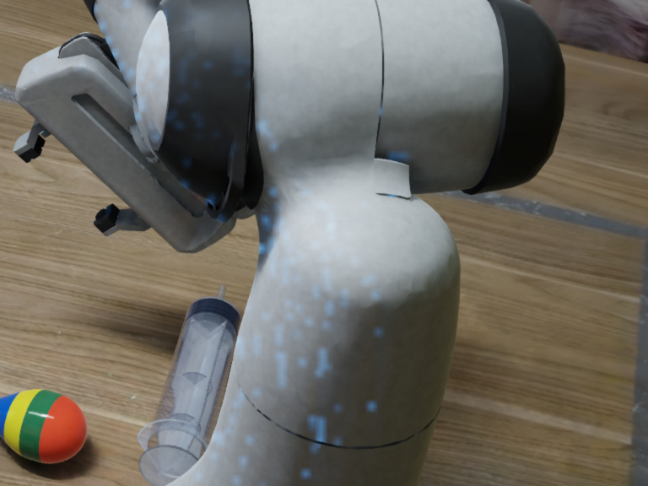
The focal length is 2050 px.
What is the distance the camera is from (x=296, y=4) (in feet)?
3.273

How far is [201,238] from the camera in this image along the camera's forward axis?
5.251 feet

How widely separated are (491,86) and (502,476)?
76.1 centimetres

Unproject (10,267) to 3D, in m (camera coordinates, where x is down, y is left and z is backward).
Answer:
(0.022, 0.275, -1.795)

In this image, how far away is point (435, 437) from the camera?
68.37 inches

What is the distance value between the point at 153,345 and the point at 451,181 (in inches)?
30.00

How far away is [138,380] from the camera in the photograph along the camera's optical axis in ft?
5.668

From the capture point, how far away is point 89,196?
187.4 centimetres

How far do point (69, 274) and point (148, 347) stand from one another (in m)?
0.106

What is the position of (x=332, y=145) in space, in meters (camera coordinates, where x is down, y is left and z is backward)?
(-0.047, -0.004, -0.994)

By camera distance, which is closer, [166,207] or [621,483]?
[166,207]

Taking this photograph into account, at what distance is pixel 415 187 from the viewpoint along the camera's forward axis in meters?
1.035

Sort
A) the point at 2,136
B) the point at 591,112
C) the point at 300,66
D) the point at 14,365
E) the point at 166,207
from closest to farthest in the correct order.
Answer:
the point at 300,66 < the point at 166,207 < the point at 14,365 < the point at 2,136 < the point at 591,112

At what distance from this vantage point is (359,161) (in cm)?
100.0

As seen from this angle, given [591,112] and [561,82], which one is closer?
[561,82]

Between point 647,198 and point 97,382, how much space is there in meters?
0.597

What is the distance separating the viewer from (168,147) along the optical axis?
39.43 inches
